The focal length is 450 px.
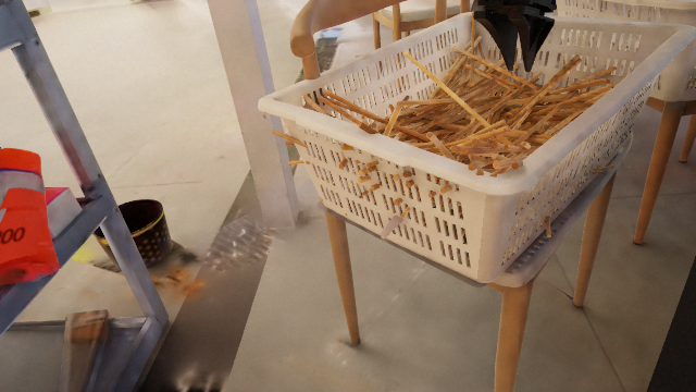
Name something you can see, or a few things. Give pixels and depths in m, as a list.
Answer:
- wooden chair (516, 311): 0.603 m

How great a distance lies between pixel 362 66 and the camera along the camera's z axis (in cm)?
74.0

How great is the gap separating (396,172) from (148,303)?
0.810 m

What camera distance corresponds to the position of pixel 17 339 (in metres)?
1.095

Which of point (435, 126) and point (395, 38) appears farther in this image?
point (395, 38)

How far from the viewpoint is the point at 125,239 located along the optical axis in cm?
99.0

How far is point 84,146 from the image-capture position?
0.881 m

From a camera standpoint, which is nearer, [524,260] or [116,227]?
[524,260]

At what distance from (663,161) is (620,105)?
686 mm

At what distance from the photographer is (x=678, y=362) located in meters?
0.514

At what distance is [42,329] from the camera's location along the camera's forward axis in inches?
43.68

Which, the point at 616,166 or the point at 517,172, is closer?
the point at 517,172

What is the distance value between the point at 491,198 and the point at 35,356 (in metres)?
1.116

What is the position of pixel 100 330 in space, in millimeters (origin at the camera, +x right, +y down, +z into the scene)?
(-578, 314, 1049)

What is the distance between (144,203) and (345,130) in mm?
1134

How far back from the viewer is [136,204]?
4.721ft

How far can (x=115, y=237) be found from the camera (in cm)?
96.5

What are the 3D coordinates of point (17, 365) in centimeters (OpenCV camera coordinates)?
(-75.2, 38.5, 102.3)
